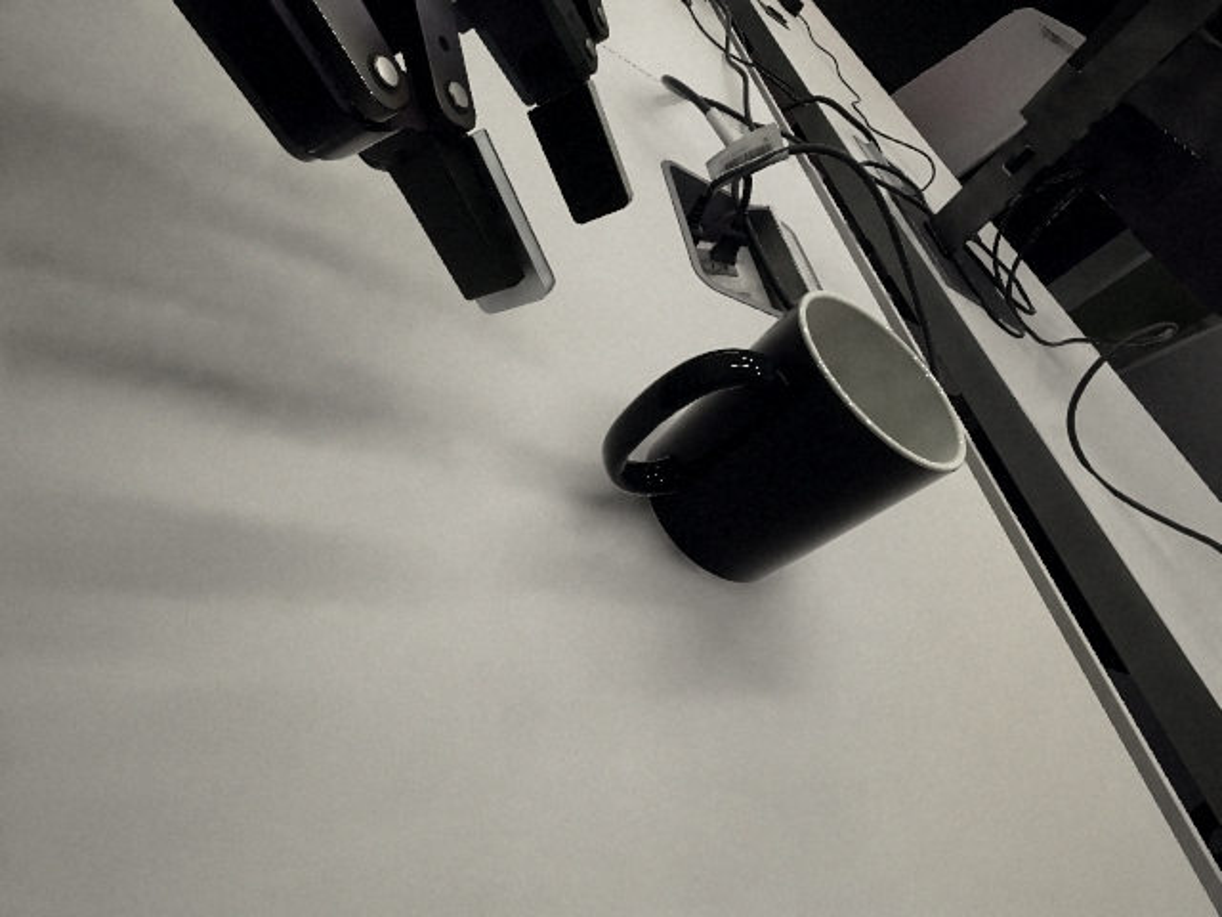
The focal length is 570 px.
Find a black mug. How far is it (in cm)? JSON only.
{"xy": [829, 384], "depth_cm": 17.8}
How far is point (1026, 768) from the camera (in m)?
0.28
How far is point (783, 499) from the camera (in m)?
0.20
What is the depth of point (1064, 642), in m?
0.38
